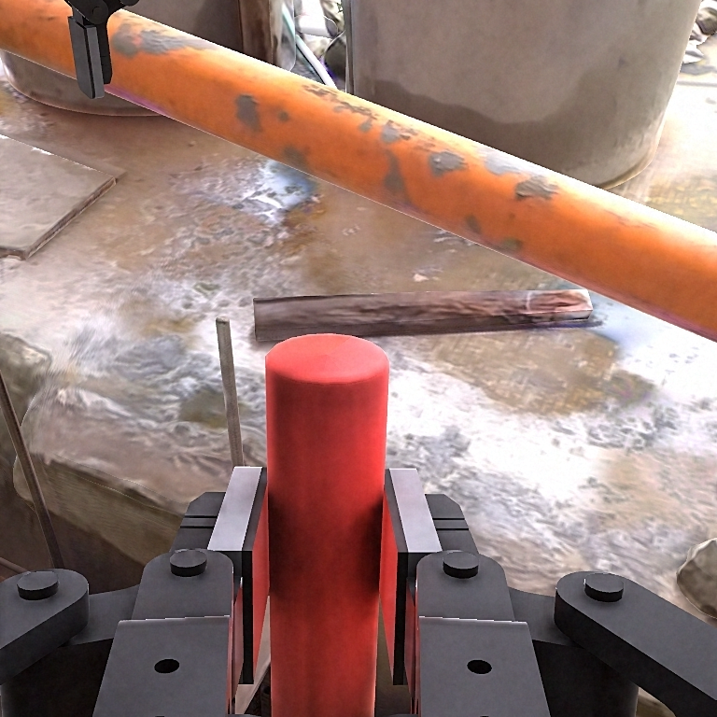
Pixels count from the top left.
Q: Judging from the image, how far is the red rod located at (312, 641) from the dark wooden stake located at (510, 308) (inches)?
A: 38.4
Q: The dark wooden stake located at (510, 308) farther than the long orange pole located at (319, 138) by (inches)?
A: 13.1
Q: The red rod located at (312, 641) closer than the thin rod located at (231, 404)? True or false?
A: True.
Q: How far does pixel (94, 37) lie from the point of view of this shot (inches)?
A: 16.8
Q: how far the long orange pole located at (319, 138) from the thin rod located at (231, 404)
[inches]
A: 10.1
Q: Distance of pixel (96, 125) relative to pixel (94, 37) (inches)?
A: 46.0
